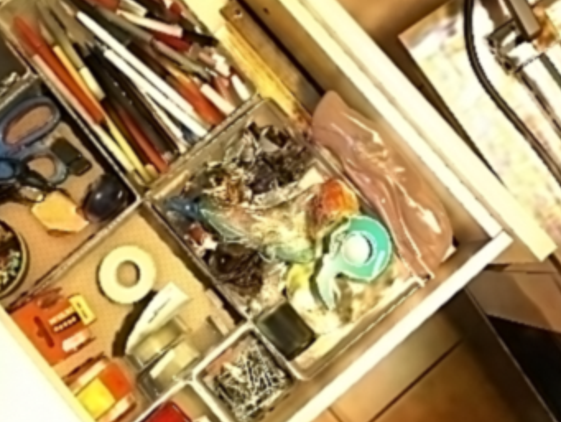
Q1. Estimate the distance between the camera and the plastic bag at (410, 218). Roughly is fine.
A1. 0.92 m

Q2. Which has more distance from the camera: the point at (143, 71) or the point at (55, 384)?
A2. the point at (143, 71)

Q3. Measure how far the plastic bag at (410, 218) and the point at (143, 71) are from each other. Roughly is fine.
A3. 0.29 m

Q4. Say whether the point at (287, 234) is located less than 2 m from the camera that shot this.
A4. yes

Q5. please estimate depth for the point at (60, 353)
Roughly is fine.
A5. 0.90 m

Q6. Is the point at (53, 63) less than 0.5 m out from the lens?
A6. no

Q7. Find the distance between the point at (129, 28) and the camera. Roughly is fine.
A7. 0.96 m

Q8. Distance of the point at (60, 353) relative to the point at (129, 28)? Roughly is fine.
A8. 0.31 m

